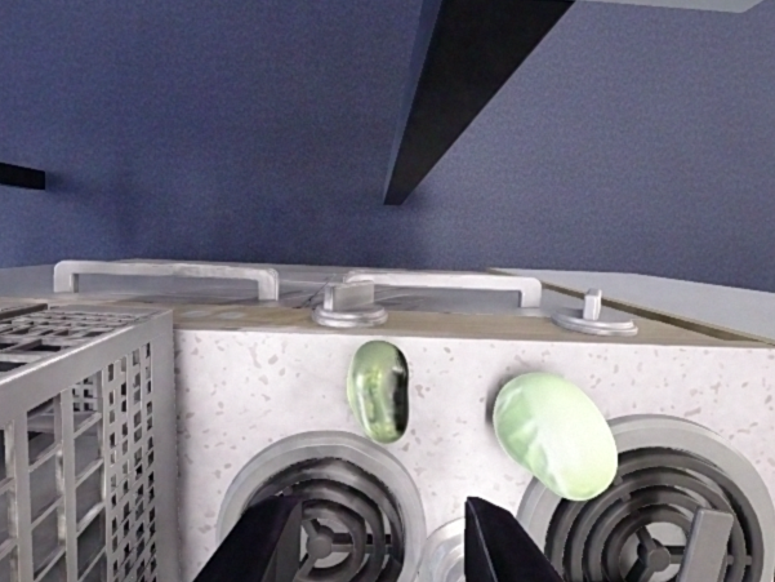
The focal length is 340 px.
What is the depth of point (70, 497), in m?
0.12
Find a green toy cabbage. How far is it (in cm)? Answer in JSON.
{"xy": [574, 463], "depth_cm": 14.6}
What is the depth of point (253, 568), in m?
0.08
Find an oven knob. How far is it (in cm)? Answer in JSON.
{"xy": [618, 323], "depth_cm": 24.3}
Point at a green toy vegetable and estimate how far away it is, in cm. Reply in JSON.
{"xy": [378, 372], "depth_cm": 16.5}
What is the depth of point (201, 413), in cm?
19.6
